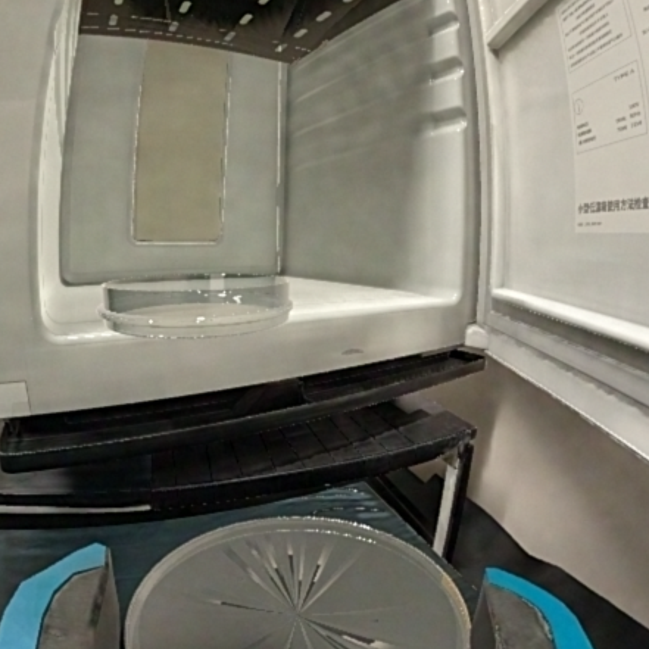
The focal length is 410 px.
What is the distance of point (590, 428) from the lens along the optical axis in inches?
9.62

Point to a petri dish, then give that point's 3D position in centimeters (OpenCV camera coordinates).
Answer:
[243,611], at (-2.2, 8.1, 9.5)

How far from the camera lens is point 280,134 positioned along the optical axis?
46.5 centimetres

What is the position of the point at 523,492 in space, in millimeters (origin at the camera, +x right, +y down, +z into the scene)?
(170, 144, 305)

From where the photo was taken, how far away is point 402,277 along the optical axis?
0.339m

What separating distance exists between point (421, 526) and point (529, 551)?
0.352ft

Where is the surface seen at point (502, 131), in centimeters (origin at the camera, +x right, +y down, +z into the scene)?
(11.9, -12.6, 23.5)

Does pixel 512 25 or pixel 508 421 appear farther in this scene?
pixel 508 421

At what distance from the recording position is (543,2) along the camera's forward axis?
0.508 feet

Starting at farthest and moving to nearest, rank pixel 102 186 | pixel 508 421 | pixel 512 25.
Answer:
pixel 102 186 → pixel 508 421 → pixel 512 25

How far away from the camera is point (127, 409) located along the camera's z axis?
187mm

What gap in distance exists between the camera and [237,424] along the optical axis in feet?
0.626

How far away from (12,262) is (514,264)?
26.9 cm

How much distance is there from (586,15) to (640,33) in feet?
0.138

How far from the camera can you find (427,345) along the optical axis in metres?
0.280

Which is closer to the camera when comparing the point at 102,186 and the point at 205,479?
the point at 205,479

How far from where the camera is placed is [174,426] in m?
0.197

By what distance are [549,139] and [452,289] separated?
137 millimetres
